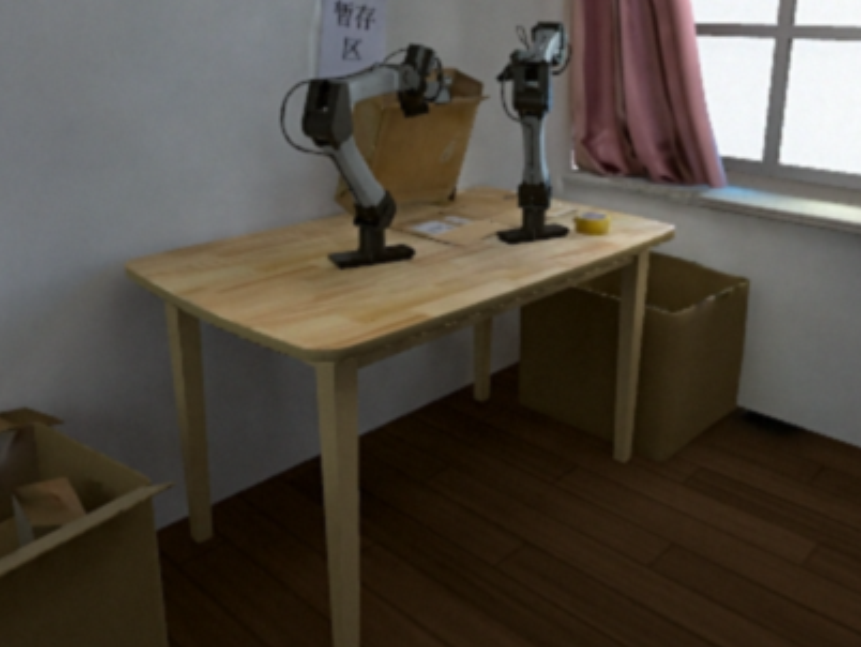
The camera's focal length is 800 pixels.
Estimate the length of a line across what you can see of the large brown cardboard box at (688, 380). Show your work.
True span: about 63.6 cm
Edge pixels: (682, 447), (700, 263)
Span in the image = sqrt((700 - 682)^2 + (447 - 263)^2) = 185 px
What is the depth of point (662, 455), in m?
2.47
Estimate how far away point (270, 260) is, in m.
1.90
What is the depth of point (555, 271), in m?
1.87
